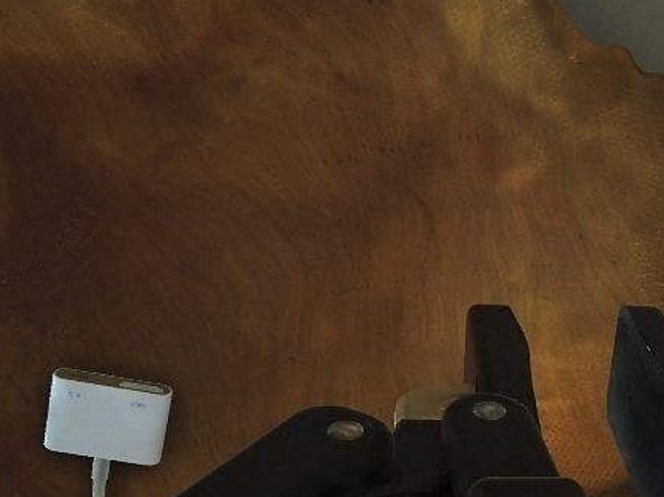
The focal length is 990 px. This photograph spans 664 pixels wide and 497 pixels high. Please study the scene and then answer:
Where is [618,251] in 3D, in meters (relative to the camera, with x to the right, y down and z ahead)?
(0.077, 0.001, 0.260)

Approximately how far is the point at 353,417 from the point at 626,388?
0.056 metres

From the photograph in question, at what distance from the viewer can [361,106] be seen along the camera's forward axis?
268 millimetres

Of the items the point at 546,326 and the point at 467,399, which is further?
the point at 546,326

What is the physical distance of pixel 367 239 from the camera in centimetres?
29.4

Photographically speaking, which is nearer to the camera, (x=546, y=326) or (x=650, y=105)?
(x=650, y=105)

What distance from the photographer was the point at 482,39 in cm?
23.6

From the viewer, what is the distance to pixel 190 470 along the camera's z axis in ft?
1.092

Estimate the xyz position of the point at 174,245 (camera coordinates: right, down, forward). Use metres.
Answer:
(-0.048, -0.001, 0.306)

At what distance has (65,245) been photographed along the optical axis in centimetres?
30.2

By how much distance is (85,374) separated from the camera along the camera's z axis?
32.2 cm

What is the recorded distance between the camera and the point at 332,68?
10.27 inches

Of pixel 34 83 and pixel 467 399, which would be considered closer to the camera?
pixel 467 399

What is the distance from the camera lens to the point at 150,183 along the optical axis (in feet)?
0.968

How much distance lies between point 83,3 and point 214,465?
0.156 m

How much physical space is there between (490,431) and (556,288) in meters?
0.163

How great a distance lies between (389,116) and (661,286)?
3.39 inches
